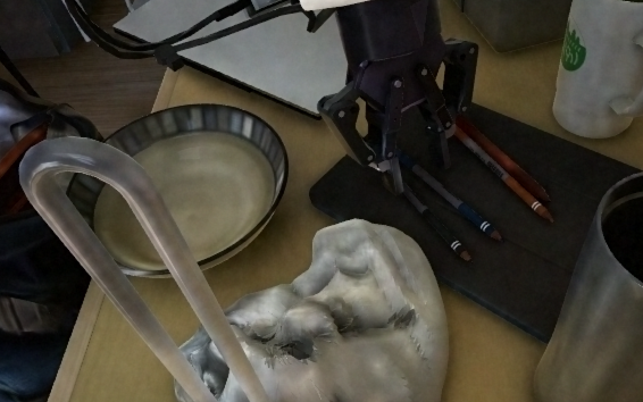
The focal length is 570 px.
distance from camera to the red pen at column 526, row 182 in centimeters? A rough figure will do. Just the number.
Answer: 50
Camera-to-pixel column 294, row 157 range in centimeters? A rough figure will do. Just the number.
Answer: 58
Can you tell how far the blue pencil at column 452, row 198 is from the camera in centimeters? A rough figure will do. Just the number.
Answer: 50
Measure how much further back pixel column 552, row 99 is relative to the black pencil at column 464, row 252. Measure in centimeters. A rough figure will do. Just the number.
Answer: 13
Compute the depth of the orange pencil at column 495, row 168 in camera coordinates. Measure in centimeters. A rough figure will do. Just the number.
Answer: 52
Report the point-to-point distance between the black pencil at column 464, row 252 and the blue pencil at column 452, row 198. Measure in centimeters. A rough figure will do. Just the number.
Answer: 6
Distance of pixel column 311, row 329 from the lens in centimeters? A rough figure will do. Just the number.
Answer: 36
